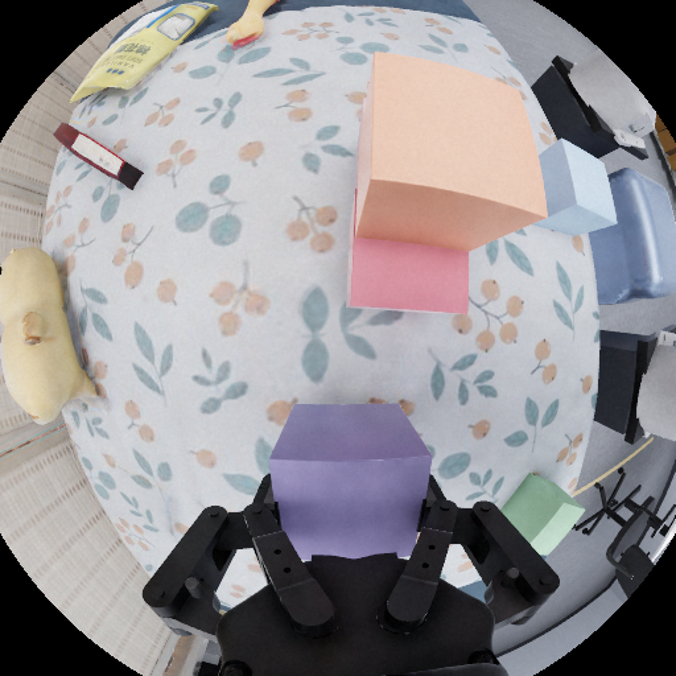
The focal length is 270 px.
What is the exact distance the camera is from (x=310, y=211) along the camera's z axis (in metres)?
0.21

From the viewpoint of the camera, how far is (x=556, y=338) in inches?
8.58

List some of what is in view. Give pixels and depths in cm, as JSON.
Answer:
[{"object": "yellow plush toy", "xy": [53, 380], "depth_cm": 14.9}, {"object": "dark red slab", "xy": [107, 165], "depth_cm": 17.0}, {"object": "pink cube", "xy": [394, 273], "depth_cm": 14.4}, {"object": "orange cube", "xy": [457, 140], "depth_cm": 7.0}]

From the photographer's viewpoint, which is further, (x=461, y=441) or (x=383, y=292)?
(x=461, y=441)

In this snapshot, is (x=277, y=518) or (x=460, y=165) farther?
(x=277, y=518)

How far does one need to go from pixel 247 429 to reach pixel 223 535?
143mm

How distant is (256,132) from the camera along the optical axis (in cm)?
19.7

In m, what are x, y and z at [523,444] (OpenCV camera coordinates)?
(0.204, 0.117, 0.230)

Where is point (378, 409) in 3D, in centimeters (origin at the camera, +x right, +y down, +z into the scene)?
(2.5, 4.5, 16.1)

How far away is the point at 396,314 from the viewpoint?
0.708ft

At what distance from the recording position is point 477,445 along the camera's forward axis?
0.23 m

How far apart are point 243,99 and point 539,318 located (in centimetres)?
38.1

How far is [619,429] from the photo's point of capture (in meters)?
0.25

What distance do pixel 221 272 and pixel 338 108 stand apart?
0.643 ft

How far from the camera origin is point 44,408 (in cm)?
13.6

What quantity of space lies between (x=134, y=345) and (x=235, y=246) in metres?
0.14

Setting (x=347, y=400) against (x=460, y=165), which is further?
(x=347, y=400)

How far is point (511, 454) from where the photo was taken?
9.12 inches
